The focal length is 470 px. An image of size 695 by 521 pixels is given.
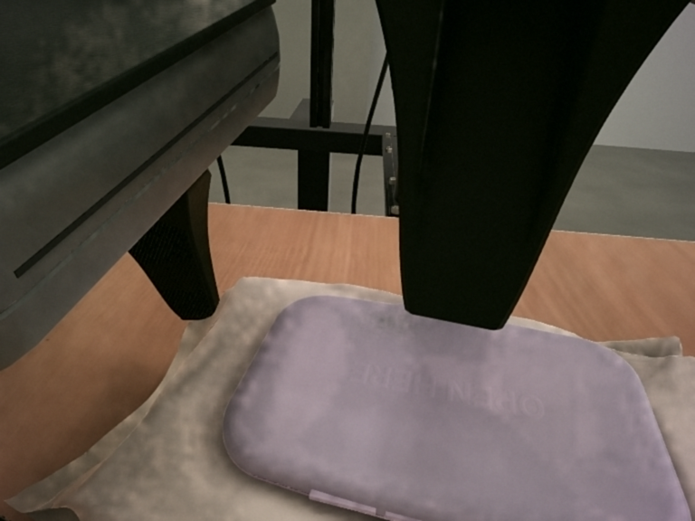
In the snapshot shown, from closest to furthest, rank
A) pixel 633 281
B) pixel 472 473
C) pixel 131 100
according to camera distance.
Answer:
pixel 131 100 → pixel 472 473 → pixel 633 281

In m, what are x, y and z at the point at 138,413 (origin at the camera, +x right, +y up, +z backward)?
(-0.073, -0.053, -0.162)

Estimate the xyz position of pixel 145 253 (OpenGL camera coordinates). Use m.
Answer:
(-0.087, 0.003, -0.199)

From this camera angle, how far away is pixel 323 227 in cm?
36.7

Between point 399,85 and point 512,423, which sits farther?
point 512,423

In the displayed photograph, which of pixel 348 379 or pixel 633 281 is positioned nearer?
pixel 348 379

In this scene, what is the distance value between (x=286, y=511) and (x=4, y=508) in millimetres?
126

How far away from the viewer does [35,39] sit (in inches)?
3.21

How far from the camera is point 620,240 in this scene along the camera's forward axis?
0.377 m

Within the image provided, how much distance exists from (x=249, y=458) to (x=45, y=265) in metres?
0.067

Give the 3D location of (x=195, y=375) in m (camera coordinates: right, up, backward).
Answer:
(-0.044, -0.033, -0.134)

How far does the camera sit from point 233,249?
329 millimetres

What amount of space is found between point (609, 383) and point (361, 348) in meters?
0.069

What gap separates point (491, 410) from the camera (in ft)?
0.392

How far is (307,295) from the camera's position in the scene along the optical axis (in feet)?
0.571

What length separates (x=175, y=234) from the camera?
0.188m

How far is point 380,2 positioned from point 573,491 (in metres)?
0.106

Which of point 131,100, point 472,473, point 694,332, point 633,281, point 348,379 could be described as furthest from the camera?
point 633,281

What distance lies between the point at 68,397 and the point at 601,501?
0.683 feet

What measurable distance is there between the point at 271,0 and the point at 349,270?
209 mm

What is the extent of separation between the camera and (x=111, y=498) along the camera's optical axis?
0.105 metres

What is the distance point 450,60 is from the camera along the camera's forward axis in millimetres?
88

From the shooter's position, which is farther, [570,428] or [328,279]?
[328,279]
